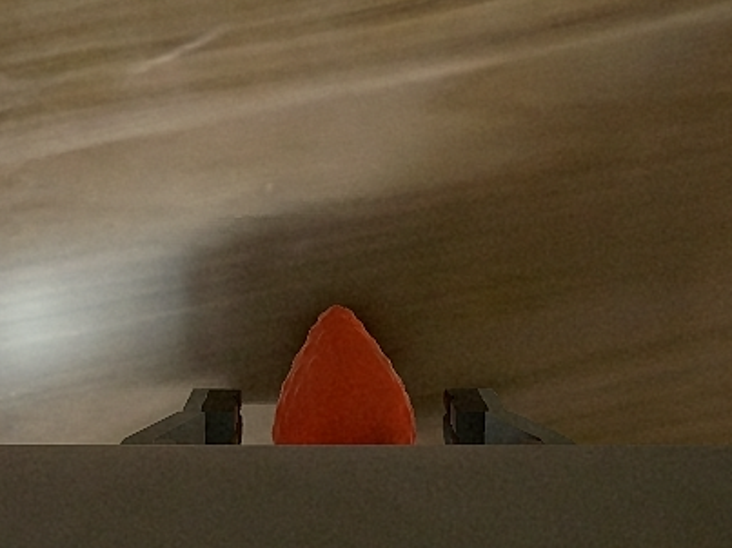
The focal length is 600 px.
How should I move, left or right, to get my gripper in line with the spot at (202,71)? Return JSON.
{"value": "left"}
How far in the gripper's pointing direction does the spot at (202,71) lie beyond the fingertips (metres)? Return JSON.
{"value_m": 0.011}
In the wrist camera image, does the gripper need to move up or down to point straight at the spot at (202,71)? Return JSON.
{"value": "up"}
